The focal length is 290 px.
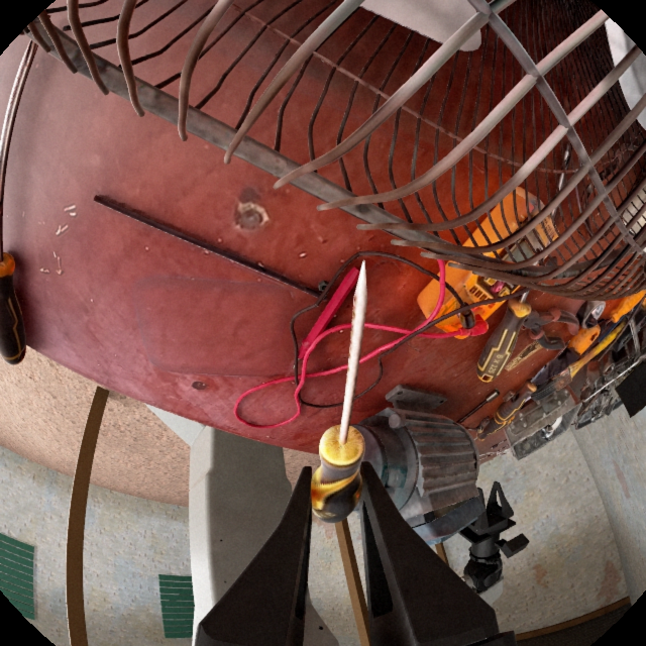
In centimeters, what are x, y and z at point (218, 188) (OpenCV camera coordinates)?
(-4.9, -6.3, 11.9)

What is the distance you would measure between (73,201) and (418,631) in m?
0.204

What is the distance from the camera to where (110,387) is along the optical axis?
20.1 cm

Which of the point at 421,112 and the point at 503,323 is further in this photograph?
the point at 503,323

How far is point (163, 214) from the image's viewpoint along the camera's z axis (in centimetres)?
12.0

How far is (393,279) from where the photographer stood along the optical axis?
0.576 ft

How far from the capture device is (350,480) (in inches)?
3.27

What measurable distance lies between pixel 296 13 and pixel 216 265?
132 millimetres

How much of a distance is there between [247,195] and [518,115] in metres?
0.156

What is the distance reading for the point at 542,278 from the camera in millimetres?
54

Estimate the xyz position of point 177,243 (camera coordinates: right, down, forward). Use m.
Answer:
(-0.076, -0.041, 0.133)

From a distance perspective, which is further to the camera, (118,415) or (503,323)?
(118,415)

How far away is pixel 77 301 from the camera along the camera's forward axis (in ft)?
0.458

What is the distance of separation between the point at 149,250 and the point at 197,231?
3.0 cm

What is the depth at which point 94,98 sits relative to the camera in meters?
0.071

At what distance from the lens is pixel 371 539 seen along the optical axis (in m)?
0.084

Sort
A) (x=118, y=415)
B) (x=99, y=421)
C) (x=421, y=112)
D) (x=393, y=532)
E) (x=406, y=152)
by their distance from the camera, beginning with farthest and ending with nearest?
1. (x=118, y=415)
2. (x=99, y=421)
3. (x=406, y=152)
4. (x=421, y=112)
5. (x=393, y=532)
